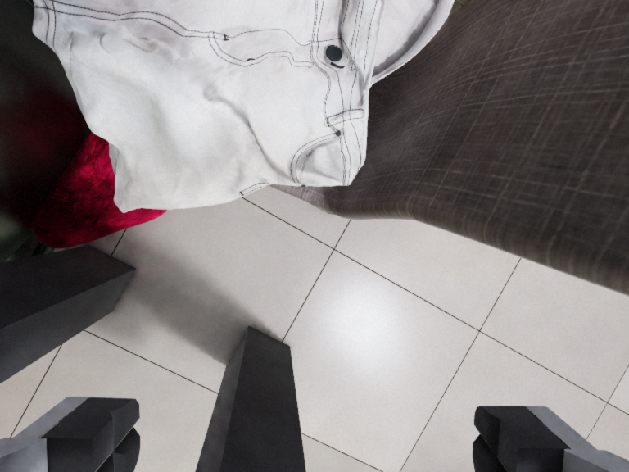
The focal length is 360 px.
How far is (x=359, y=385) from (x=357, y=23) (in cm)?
104.1

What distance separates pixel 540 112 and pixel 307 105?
21.1 cm

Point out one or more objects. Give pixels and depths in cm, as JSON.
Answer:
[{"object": "white laundry bag", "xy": [445, 5], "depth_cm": 42.2}]

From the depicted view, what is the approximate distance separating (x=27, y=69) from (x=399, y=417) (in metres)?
1.29

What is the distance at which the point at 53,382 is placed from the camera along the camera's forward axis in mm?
1029

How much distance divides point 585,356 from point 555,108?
1260 millimetres

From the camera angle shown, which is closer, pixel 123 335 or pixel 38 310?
pixel 38 310

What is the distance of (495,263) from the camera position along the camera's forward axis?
1.16 meters

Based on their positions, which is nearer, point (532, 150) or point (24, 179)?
point (532, 150)

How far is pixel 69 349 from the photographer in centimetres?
102.7

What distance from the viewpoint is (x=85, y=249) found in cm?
96.4

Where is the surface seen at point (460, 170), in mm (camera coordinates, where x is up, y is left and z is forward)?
(67, -148, 367)

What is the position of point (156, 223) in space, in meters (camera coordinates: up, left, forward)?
(0.036, 0.450, 1.029)

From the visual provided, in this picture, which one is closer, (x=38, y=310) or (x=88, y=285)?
(x=38, y=310)

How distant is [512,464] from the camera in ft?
0.22

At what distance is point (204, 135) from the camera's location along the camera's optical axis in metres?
0.34

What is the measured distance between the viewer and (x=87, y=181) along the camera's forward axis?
2.960 feet

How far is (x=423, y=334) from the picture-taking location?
3.765 ft
